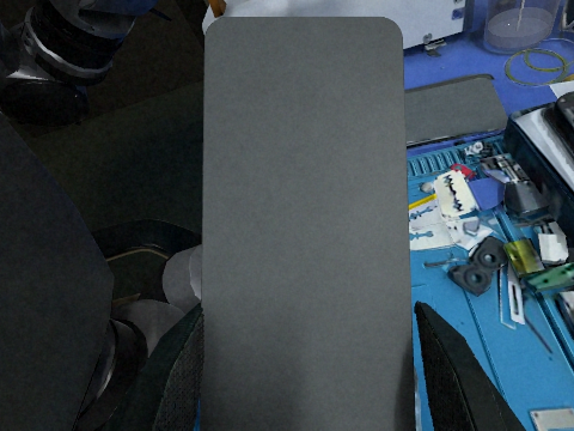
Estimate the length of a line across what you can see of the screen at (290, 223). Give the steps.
Physical size ≈ 6.9 cm
Edge pixels: (202, 223), (408, 223)
Apparent size = 408 - 202 = 206 px
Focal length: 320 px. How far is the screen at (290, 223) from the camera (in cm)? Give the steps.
Distance from the camera = focal length * physical size / apparent size = 320 * 6.9 / 206 = 10.7 cm
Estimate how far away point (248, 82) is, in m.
0.11
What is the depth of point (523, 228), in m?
0.21
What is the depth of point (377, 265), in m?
0.11
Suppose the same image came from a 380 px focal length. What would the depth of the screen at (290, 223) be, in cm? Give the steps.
Distance from the camera = focal length * physical size / apparent size = 380 * 6.9 / 206 = 12.7 cm
